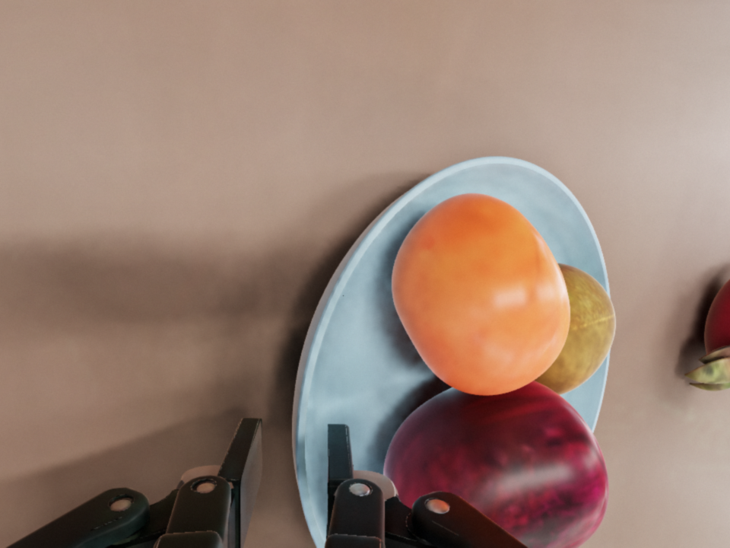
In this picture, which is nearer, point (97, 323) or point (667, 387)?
point (97, 323)

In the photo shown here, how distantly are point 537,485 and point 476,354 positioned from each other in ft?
0.169

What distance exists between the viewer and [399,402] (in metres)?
0.212

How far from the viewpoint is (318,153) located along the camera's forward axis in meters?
0.176

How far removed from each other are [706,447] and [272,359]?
1.589 feet

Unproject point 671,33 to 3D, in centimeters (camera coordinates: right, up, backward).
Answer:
(20.6, 16.3, -33.1)

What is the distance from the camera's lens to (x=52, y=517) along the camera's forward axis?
0.441 feet

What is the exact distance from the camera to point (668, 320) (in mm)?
384

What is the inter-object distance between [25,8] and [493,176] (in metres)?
0.175

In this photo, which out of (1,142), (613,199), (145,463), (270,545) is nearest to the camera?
(1,142)

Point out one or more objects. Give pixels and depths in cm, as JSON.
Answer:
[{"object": "orange fruit", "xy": [496, 267], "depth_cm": 15.0}]

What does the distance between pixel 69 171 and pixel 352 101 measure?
0.341ft

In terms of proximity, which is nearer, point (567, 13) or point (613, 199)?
point (567, 13)

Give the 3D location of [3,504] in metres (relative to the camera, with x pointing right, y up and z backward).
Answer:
(-0.104, -0.066, -0.126)

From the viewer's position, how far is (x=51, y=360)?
130 millimetres

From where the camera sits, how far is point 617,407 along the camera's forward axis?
1.148ft

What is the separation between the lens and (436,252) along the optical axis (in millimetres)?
160

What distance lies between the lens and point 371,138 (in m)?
0.190
